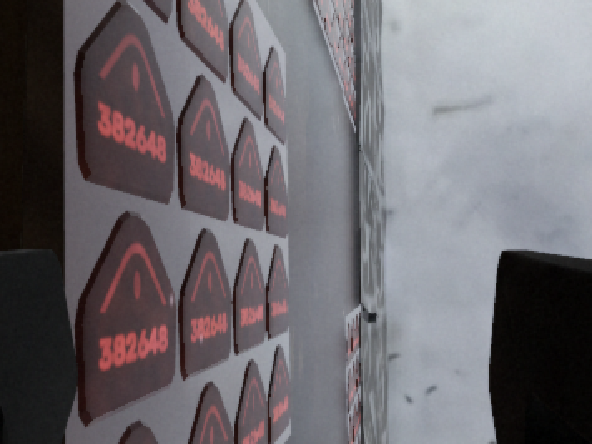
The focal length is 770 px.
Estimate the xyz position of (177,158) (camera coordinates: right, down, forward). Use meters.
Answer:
(-0.020, -0.011, 0.132)

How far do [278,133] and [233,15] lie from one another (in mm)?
59

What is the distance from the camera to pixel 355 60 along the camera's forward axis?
59.5 centimetres

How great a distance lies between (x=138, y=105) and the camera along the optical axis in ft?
0.370

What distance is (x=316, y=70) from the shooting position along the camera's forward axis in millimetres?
362

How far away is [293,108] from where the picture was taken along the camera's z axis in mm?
283

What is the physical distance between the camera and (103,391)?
97 mm

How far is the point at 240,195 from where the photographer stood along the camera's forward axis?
7.00 inches

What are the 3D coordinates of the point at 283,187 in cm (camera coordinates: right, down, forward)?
(-0.4, -1.1, 24.0)

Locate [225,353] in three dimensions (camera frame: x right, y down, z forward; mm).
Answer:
(-14, 27, 160)

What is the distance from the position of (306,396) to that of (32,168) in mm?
178

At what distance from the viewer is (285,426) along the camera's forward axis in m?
0.231

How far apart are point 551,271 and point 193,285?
0.096 meters

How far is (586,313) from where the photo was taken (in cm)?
4.2

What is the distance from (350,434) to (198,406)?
13.98 inches

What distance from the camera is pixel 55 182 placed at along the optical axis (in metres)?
0.148

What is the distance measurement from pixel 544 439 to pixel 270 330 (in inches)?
6.19

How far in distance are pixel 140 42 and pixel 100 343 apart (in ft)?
0.146
